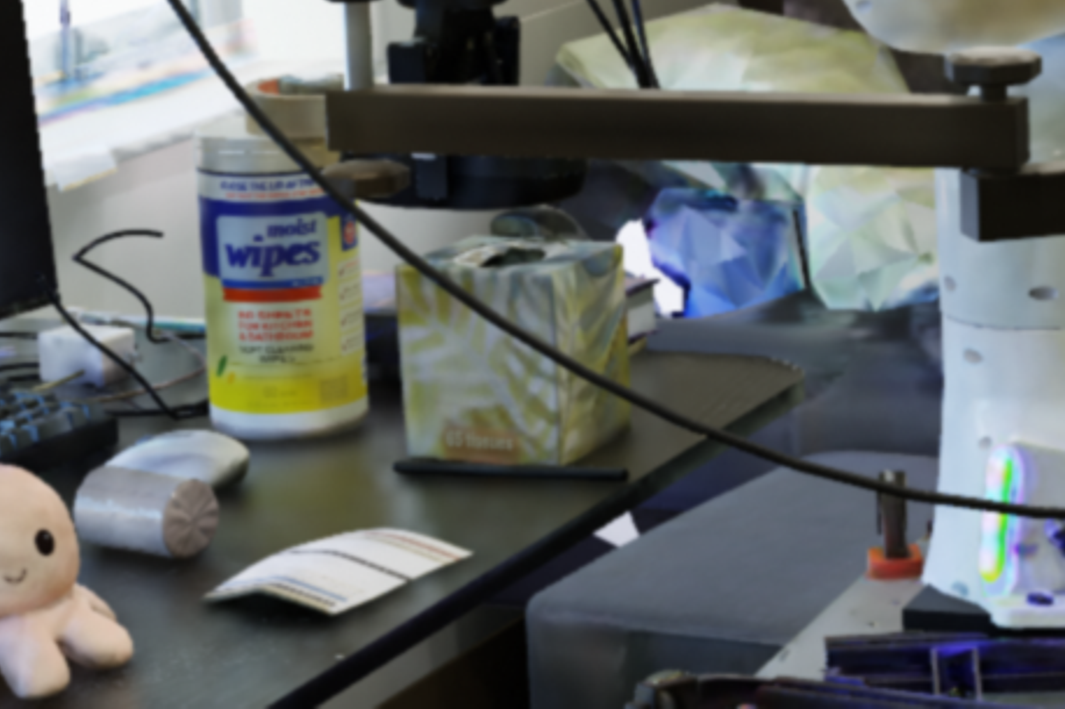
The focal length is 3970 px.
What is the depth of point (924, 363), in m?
3.905
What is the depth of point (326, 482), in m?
2.569
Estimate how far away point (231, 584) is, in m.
2.316
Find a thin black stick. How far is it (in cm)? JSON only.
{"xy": [477, 470], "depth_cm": 255.5}
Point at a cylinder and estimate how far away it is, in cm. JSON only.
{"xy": [180, 528], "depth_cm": 239.3}
